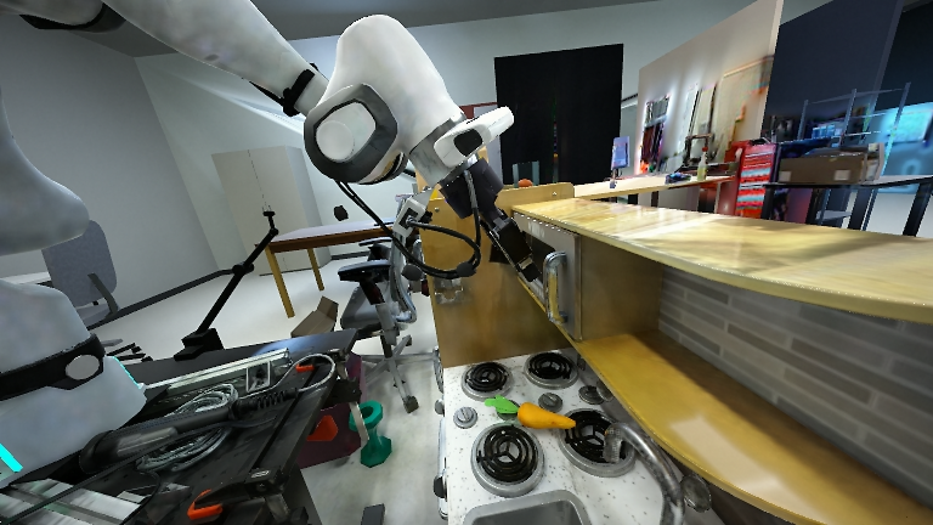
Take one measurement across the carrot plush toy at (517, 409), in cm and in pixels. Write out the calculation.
Actual span ≈ 16.0 cm
Edges: (487, 398), (564, 428)
Apparent span = √((564 − 487)² + (428 − 398)²) = 83 px
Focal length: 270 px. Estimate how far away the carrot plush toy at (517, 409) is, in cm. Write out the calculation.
Depth = focal length × actual span / apparent span = 270 × 16.0 / 83 = 52.0 cm
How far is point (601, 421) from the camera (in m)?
0.536
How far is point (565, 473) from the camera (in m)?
0.468
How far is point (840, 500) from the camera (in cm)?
19.7
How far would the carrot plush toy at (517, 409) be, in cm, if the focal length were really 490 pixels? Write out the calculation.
Depth = focal length × actual span / apparent span = 490 × 16.0 / 83 = 94.5 cm
